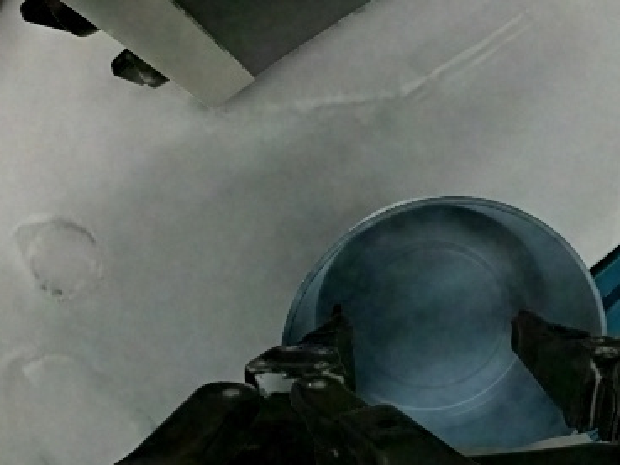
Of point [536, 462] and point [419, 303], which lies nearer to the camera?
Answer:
It looks like point [536, 462] is nearer.
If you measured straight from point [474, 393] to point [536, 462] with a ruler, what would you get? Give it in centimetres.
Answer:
Best guess: 13.8 cm.
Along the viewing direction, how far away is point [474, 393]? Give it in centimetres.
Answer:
20.5 cm or so.
